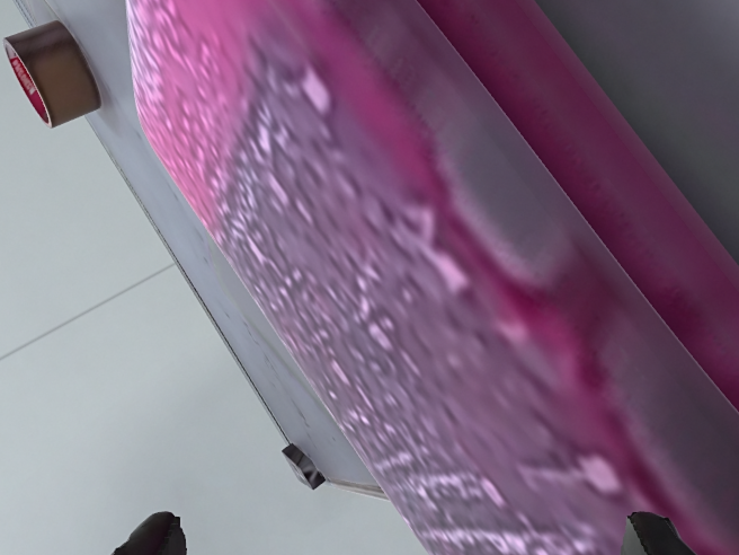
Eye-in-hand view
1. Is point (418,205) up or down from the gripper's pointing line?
up
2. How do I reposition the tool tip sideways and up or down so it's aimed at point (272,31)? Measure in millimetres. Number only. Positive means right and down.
(-31, -45)
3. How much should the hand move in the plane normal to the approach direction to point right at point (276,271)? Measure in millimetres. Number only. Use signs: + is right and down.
(-42, 53)
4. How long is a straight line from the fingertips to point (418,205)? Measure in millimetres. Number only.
78
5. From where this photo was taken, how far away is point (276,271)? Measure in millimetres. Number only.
255
